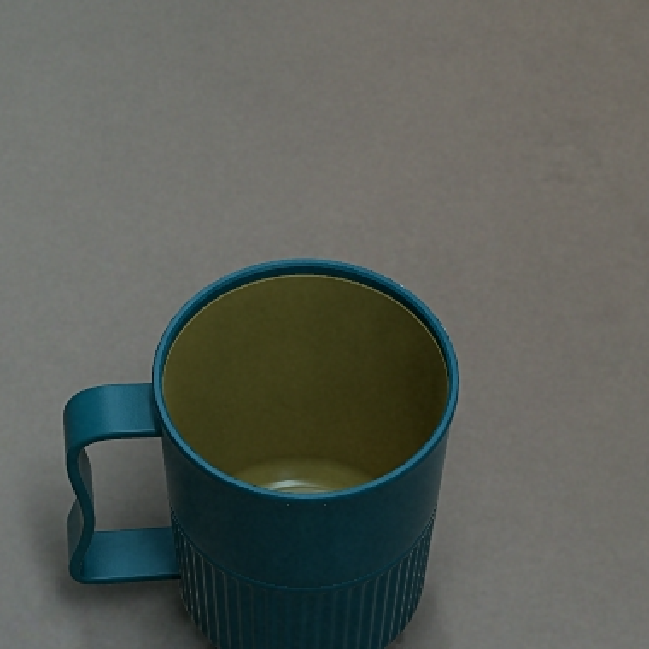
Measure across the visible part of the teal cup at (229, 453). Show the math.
True span ≈ 10.5 cm
Opposite edges: (64, 453), (445, 453)
Apparent span = 445 - 64 = 381 px
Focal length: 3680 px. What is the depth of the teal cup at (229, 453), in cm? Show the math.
Distance = focal length · true span / apparent span = 3680 · 10.5 / 381 = 101.4 cm
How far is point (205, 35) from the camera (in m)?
1.232
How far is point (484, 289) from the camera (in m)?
1.166
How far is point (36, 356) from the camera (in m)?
1.138
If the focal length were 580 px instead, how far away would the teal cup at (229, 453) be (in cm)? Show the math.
Distance = focal length · true span / apparent span = 580 · 10.5 / 381 = 16.0 cm
